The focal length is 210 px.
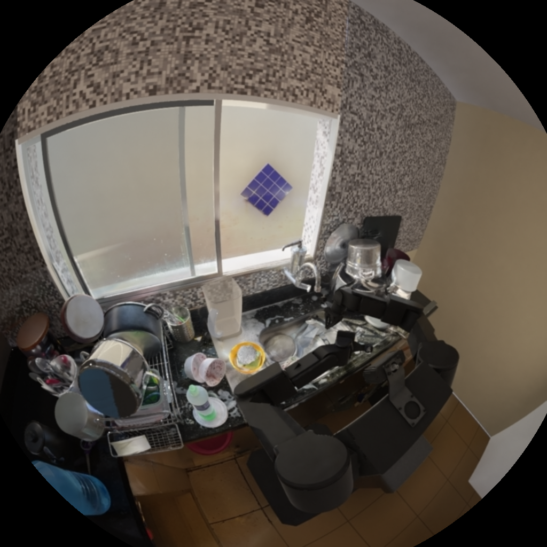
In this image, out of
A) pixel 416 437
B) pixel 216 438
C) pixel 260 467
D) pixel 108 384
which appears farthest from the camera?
pixel 216 438

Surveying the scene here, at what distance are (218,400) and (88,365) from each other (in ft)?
1.554

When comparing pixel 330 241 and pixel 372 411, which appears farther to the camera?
pixel 330 241

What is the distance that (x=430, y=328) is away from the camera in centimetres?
55.7

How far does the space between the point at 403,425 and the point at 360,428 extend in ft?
0.287

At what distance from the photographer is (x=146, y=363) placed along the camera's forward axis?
0.543 metres

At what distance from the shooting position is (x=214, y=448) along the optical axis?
1.118 meters

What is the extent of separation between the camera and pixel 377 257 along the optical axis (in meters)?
1.004

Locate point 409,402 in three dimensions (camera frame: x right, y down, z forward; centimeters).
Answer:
(25.9, 24.6, 29.2)

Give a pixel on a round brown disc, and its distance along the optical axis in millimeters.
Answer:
(38, 322), 459 millimeters

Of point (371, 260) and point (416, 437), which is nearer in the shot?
point (416, 437)

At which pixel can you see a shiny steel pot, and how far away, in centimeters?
(114,380), 38.6 centimeters

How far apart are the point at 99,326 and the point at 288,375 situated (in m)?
0.663

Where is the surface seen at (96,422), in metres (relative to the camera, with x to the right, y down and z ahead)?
(-0.554, 0.469, 0.377)

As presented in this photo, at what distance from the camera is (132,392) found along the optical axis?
407 millimetres

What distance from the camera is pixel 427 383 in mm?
321

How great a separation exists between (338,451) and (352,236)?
1.098m

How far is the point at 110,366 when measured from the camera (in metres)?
0.393

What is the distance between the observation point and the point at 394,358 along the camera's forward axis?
325mm
